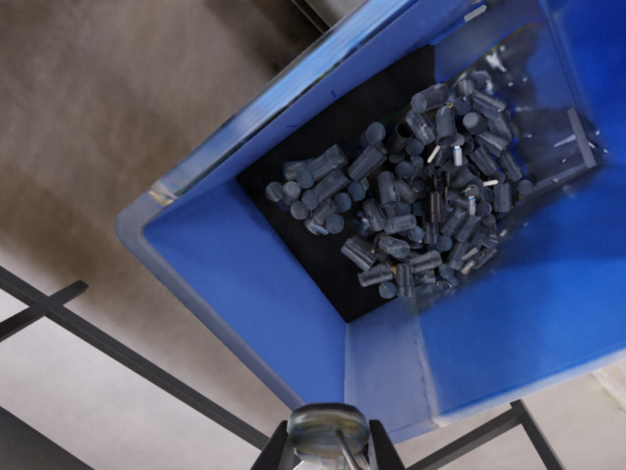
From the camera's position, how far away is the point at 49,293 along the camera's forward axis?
108.4 centimetres

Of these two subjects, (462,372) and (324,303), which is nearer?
(462,372)

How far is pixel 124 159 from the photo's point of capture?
0.860m

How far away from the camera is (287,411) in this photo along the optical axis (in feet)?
3.752

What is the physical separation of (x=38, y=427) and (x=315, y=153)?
1.847 m

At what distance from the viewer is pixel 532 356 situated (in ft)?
0.904

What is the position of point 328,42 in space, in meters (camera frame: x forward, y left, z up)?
(0.183, -0.012, 0.128)

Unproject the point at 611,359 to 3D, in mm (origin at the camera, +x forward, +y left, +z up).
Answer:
(240, -295, -122)

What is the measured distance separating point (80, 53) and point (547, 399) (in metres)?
1.830

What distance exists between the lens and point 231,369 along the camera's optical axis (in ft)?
3.608

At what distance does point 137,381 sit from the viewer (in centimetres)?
119.1

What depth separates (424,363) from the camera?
13.76 inches

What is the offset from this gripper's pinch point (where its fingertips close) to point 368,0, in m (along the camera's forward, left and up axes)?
(0.090, -0.030, 0.207)

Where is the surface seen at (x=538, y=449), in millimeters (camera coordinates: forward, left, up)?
(726, -656, -617)

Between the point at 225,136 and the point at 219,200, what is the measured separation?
175mm

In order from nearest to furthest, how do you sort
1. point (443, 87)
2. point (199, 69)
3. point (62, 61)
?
point (443, 87) → point (199, 69) → point (62, 61)

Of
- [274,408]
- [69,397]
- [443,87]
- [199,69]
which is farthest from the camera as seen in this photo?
[69,397]

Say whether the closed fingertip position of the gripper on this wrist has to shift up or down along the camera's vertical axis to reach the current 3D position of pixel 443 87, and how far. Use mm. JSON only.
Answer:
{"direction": "up", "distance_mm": 232}

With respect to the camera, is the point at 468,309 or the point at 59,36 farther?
the point at 59,36

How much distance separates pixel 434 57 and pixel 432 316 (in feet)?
1.262

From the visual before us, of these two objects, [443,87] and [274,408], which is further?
[274,408]

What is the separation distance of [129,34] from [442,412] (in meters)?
1.016

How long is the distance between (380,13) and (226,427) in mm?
1226

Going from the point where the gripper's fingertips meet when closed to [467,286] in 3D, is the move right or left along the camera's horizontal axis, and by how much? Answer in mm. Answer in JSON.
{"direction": "right", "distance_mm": 229}

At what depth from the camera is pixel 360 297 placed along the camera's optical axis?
48.0 cm

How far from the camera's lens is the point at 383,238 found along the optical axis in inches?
14.02

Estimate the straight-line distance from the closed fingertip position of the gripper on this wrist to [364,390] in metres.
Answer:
0.342
